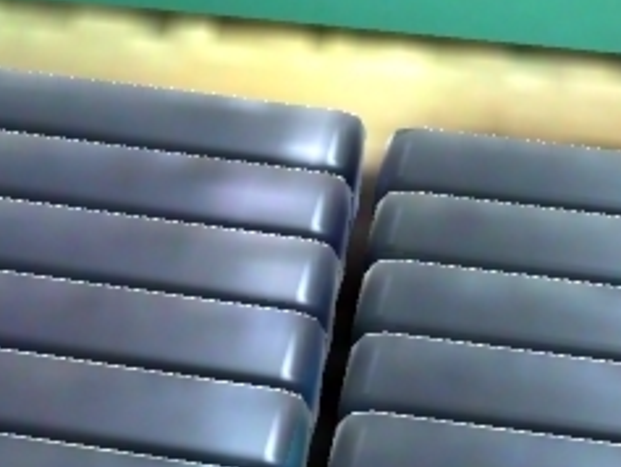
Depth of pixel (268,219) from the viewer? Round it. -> 29 cm
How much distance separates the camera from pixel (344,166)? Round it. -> 30 cm
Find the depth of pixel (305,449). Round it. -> 27 cm
